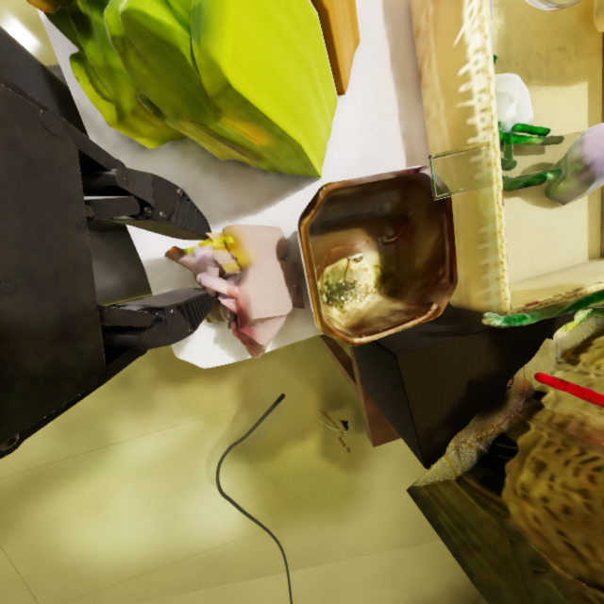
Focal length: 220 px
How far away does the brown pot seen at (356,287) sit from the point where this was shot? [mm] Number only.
228
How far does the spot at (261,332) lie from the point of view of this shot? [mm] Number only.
174
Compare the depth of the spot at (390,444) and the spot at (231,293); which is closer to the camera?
spot at (231,293)
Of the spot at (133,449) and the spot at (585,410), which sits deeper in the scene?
spot at (133,449)
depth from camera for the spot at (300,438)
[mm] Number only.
907
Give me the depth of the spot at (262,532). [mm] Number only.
954
